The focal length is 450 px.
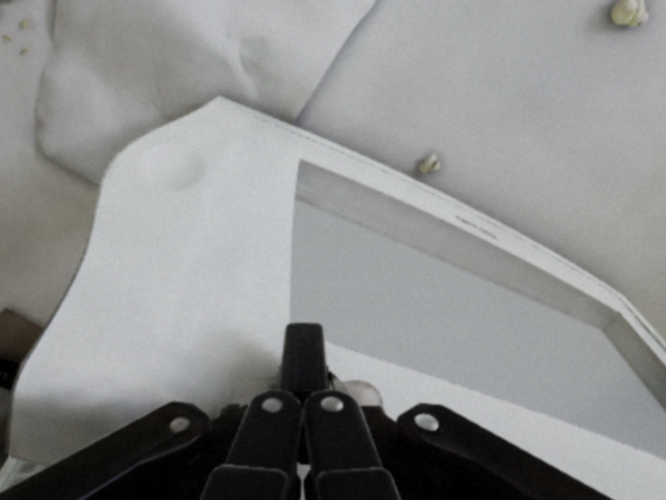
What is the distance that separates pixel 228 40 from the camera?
13.14 inches

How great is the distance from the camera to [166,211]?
18.6cm

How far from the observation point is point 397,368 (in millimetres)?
168

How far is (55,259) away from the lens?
1.420 feet

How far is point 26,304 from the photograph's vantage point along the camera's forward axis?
46.0 centimetres

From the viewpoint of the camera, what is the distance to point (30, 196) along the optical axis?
399 mm

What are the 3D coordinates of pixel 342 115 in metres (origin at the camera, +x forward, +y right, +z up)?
(0.378, 0.006, 0.106)

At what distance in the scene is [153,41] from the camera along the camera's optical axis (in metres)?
0.332

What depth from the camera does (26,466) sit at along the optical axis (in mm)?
275

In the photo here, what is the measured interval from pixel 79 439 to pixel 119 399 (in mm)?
18

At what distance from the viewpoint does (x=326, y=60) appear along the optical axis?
0.335 m

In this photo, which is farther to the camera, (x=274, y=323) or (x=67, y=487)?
(x=274, y=323)

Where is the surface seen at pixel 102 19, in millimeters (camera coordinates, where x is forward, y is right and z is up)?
(325, -163, 159)

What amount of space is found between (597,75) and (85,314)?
15.65 inches

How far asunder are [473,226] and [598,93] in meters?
0.142

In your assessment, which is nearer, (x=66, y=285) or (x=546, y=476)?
(x=546, y=476)

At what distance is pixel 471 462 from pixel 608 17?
0.382m

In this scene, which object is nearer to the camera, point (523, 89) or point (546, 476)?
point (546, 476)

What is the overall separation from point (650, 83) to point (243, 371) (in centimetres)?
40.0

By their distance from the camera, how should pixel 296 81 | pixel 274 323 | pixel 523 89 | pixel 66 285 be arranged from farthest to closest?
pixel 66 285 > pixel 523 89 > pixel 296 81 > pixel 274 323

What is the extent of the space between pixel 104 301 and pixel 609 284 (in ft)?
1.621

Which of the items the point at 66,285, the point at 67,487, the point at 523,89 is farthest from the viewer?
the point at 66,285

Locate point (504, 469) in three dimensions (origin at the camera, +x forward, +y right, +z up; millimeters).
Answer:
(74, 29, -38)
